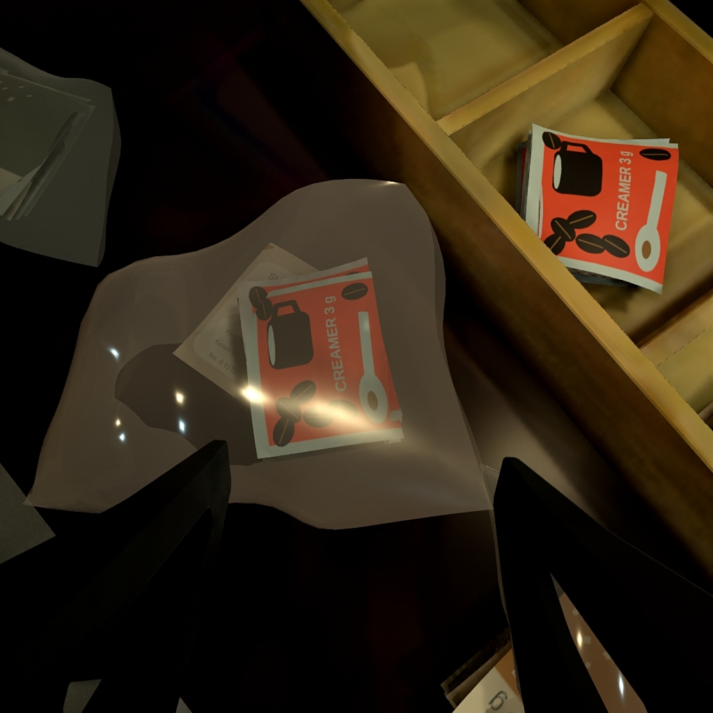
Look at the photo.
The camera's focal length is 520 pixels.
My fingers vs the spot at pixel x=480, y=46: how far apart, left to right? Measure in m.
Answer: My estimate is 0.050 m to the right.
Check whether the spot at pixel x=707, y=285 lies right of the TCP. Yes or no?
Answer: yes
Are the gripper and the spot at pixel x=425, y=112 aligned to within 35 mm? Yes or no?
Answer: no
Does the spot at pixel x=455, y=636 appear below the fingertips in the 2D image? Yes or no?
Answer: Yes.
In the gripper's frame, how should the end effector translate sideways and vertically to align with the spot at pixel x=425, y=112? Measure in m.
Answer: You'd move 0.019 m to the right and 0.062 m up.
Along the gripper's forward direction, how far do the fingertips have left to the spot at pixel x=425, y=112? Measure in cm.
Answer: Estimated 12.1 cm.
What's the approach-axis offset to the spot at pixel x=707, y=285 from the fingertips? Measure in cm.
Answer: Roughly 11.4 cm.
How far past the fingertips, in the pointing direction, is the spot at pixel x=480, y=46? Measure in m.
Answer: The spot at pixel x=480, y=46 is 0.203 m ahead.
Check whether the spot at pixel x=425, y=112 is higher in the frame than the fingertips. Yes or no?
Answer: Yes.
